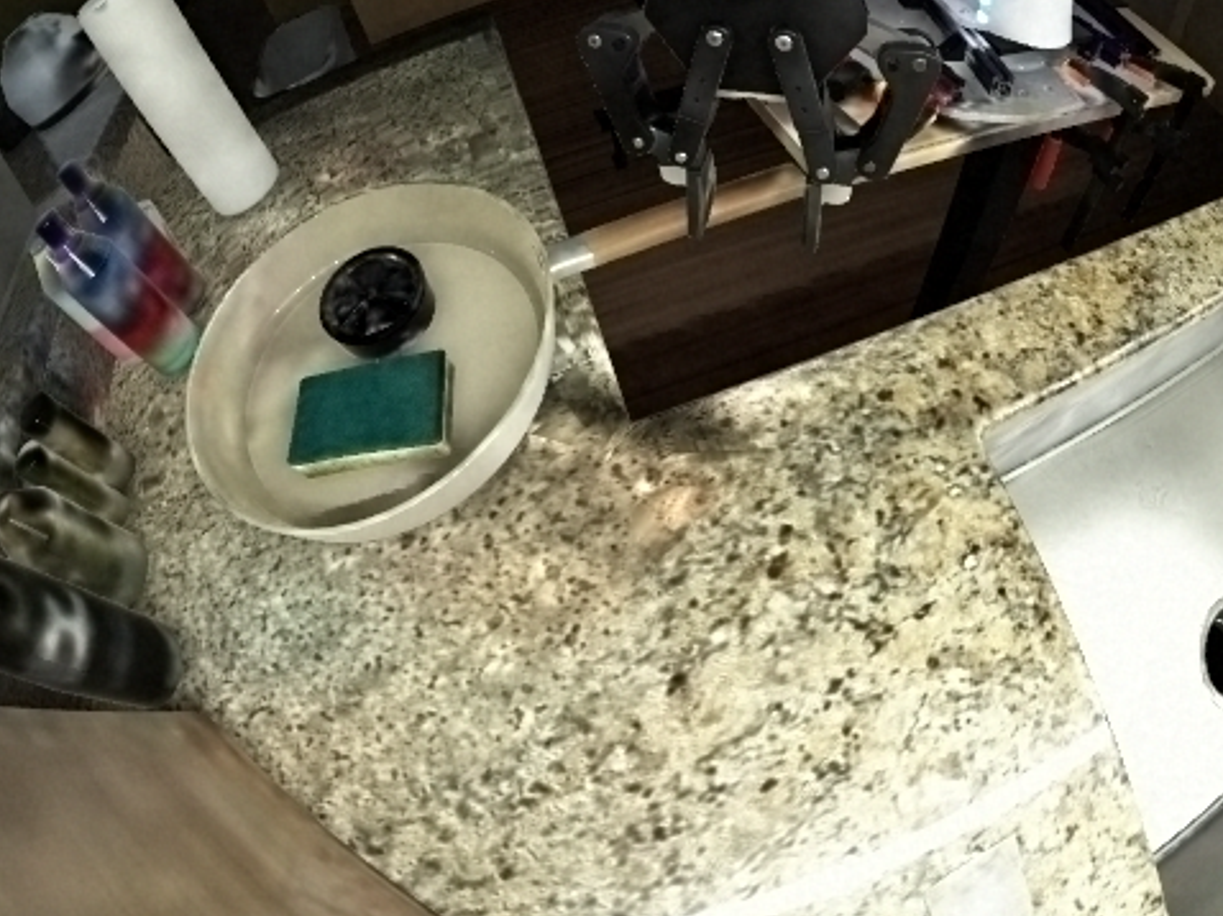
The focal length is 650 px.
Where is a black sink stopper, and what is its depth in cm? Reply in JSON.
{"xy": [405, 323], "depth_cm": 44.6}
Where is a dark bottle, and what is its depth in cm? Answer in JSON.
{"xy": [98, 630], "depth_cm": 29.5}
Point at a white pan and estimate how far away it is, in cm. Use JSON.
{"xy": [249, 356], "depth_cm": 48.4}
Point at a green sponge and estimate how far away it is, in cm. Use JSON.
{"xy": [377, 415], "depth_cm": 41.3}
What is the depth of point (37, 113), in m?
0.652
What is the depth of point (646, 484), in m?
0.380
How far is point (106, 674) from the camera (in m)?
0.294
